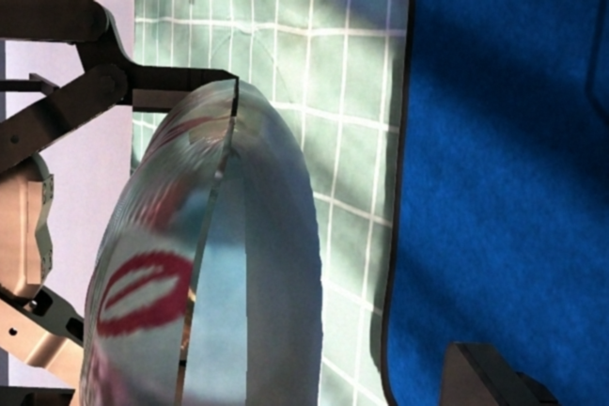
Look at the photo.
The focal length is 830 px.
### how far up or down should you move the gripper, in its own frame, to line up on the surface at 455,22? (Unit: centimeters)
5.5 up

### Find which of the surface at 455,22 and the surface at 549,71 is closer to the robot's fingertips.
surface at 549,71

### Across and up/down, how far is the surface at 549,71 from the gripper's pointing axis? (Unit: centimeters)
13.0 to the right, 3.9 up

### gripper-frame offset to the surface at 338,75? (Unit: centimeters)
7.4 to the right, 2.4 up, 31.9 forward

